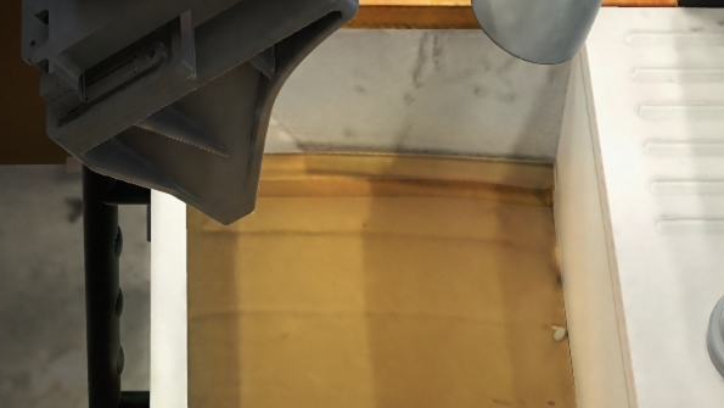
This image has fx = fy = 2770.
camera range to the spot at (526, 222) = 109.0 cm
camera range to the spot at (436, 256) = 107.1 cm
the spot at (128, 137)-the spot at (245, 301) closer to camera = The spot at (128, 137)
